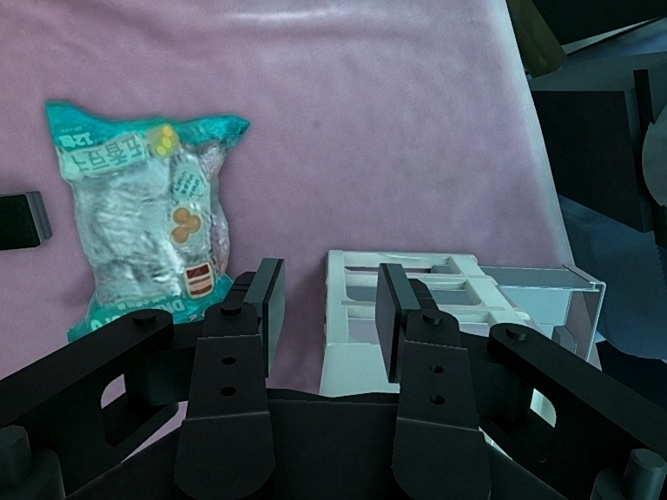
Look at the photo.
Input: Quick one: in the hand's frame, is the point at (108, 123) up or down from the tool line, and how far?
a) down: 0.03 meters
b) up: 0.03 meters
Output: b
Input: How far in front of the end effector tip, along its axis, is the point at (108, 213)?
a) 0.27 meters
b) 0.15 meters
Output: a
Input: Determine how far the end effector tips are from the point at (648, 153).
a) 0.19 meters
b) 1.83 meters
c) 0.86 meters
d) 0.40 meters
Output: d
Input: How far is the point at (108, 123) laterally from where the fingertips are?
a) left: 0.20 meters
b) right: 0.20 meters
Output: a
